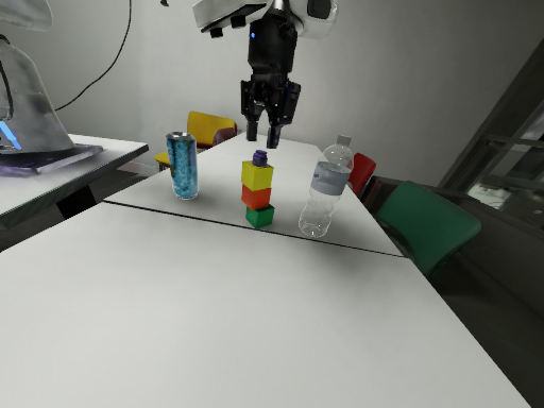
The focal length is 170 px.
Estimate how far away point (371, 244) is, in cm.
42.4
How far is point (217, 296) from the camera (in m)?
0.251
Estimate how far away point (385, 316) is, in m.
0.268
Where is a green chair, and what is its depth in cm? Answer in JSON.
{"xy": [447, 227], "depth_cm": 67.6}
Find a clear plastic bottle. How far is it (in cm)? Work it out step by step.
Pixel: (316, 214)
Edges: (307, 234), (346, 136)
Span in the image = √((346 − 307)² + (234 − 136)²) = 105 px
Actual span ≈ 22.8 cm
Depth = focal length × actual span / span in the image = 170 × 22.8 / 105 = 36.9 cm
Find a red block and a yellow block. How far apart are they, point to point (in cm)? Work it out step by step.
Red block: pixel (254, 201), depth ≈ 36.9 cm
Yellow block: pixel (259, 174), depth ≈ 34.0 cm
Offset across the image ≈ 5.6 cm
Depth offset = 36.9 − 34.0 = 2.9 cm
Total distance = √(offset across the image² + depth offset²) = √(5.6² + 2.9²) = 6.3 cm
